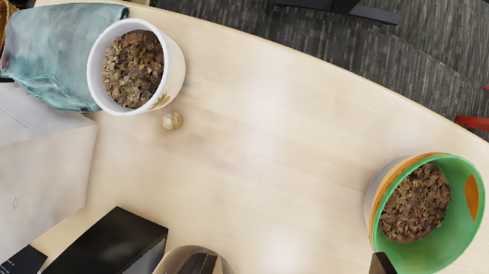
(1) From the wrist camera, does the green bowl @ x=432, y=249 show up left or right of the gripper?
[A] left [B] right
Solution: [B] right
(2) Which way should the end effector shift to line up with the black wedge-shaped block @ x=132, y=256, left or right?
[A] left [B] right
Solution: [A] left
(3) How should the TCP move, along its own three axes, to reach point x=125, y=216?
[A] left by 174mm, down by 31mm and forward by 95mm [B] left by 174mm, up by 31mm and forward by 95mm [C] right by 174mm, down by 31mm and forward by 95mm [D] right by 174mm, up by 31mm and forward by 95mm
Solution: [A] left by 174mm, down by 31mm and forward by 95mm
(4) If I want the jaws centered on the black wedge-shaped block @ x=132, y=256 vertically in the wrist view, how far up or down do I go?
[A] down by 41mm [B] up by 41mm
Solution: [A] down by 41mm
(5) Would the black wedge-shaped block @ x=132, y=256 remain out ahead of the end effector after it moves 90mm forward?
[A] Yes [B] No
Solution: [B] No
